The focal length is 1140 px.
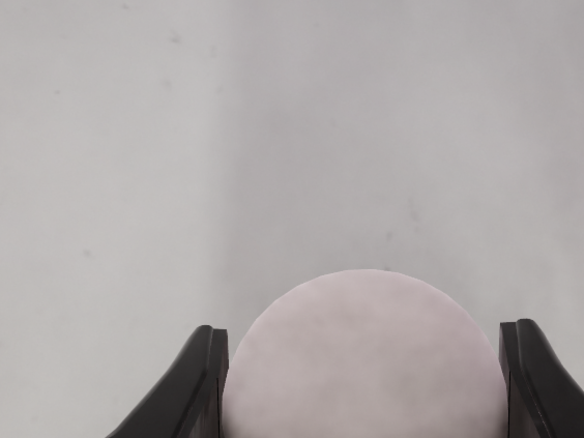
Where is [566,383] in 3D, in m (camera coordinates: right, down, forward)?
(0.024, 0.015, 0.100)

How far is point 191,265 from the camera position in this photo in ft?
0.72

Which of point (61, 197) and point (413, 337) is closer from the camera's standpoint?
point (413, 337)

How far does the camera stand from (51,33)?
22.7cm

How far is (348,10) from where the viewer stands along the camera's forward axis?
230mm

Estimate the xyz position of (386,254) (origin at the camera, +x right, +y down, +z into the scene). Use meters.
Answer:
(0.018, 0.007, 0.220)

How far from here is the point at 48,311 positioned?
0.22m

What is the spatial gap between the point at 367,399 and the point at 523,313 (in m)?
0.13

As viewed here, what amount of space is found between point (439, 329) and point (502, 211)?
13.1 centimetres

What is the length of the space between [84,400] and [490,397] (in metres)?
0.13

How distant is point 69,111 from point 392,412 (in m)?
0.15

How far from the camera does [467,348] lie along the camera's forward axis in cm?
9.6

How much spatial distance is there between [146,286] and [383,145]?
53 mm

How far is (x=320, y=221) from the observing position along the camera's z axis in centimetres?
22.1

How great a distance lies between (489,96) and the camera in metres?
0.23

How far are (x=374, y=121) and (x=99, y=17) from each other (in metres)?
0.06

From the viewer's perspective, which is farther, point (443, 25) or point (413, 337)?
point (443, 25)

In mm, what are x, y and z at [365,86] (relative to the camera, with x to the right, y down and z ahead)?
(14, -26, 227)

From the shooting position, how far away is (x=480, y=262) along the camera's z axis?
220 millimetres

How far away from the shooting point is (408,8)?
230 mm
